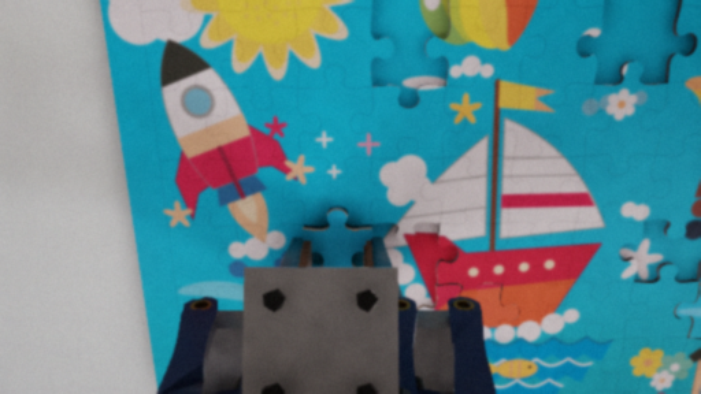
- How far is the surface at x=525, y=26 from where the picture was taken in inches? Number only.
= 7.8
- The surface at x=340, y=364 — depth in inches? Number only.
= 3.8
- What is the depth value of the surface at x=615, y=368 in inches? Number only.
= 9.6
- How far away from the viewer does the surface at x=95, y=84 sit in inches? Number only.
= 8.2
- What's the depth of the surface at x=290, y=121 in this frame in inches? Number only.
= 8.2
- In this picture, how far from the camera is the surface at x=638, y=190 in inches? Number only.
= 8.6
